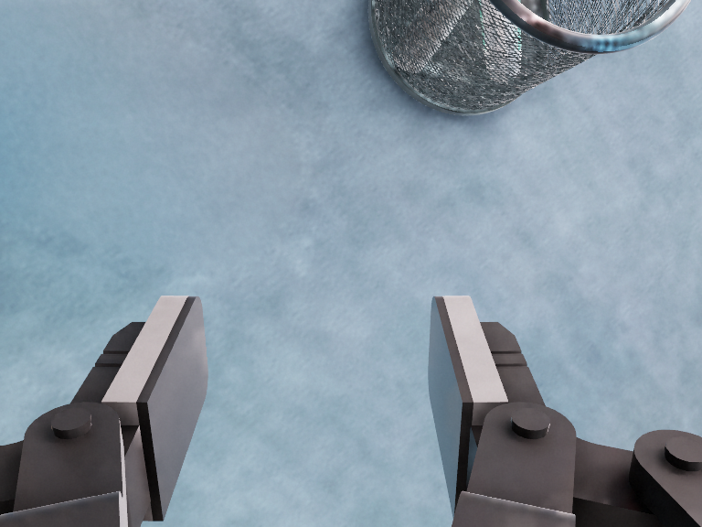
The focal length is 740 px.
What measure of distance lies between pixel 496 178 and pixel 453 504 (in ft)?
0.736

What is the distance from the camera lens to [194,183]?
0.286m

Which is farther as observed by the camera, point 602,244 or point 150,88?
point 602,244

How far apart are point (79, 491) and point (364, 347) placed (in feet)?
0.715

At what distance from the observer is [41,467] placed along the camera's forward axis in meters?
0.091

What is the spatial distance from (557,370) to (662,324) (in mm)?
58

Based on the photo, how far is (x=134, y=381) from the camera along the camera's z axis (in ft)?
0.360

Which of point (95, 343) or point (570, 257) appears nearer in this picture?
point (95, 343)

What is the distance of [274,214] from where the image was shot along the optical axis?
294 millimetres

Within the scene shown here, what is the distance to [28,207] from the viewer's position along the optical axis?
10.65 inches

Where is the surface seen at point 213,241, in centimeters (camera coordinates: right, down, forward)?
(-5.4, -0.9, 28.7)

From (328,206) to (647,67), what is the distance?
0.167 metres

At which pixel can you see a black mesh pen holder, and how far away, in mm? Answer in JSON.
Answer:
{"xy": [460, 84], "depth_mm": 282}

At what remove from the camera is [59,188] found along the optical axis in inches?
10.77

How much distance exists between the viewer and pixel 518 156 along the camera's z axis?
32.3 centimetres

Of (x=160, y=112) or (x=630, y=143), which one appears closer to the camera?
(x=160, y=112)

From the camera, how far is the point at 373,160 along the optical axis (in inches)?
12.04

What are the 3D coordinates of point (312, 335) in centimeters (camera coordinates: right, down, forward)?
(-1.6, 2.9, 29.6)
